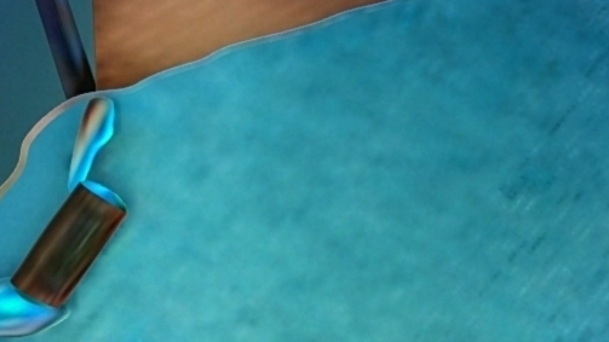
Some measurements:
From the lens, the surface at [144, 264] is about 182 millimetres away.
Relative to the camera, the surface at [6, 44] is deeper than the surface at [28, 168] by 236 millimetres.
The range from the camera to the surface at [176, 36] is 189 millimetres.
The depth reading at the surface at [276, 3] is 190 millimetres.
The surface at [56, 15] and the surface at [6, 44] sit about 278 millimetres from each other.
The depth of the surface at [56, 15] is 168 millimetres.
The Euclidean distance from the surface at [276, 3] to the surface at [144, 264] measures 79 millimetres.
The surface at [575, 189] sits 187 millimetres from the camera.
